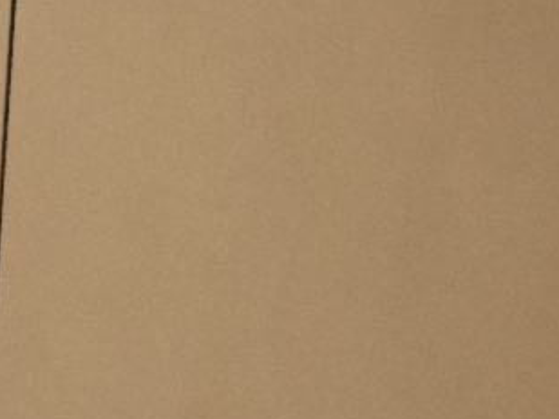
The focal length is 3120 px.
How far off is the spot at pixel column 216, row 345 from whoever took this picture, in m? Answer: 1.35 m
Judging by depth only, is the spot at pixel column 444, row 195 nearer to the viewer than the spot at pixel column 26, row 105? Reply YES or NO. Answer: YES
How far away does the spot at pixel column 151, row 239 sit from the point where this was shot, in m? Answer: 1.36 m
